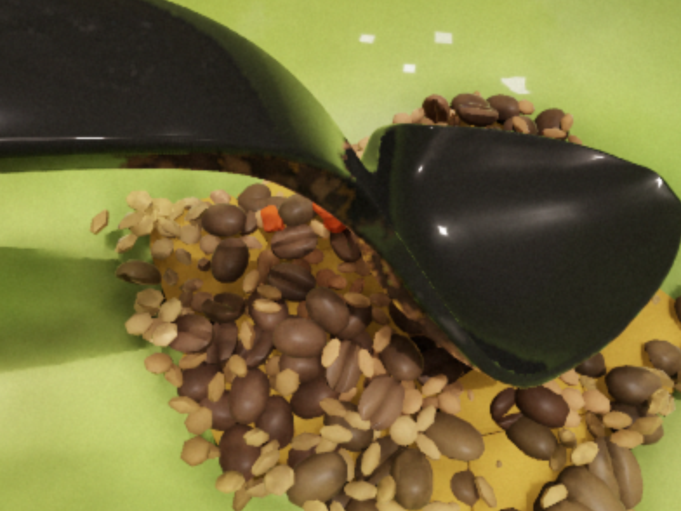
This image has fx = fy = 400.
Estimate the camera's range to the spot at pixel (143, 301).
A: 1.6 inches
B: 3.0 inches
B

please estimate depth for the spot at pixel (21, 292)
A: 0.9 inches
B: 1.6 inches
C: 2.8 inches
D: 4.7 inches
C

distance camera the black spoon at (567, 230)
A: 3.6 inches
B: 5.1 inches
A

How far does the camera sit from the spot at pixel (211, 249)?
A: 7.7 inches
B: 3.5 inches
B

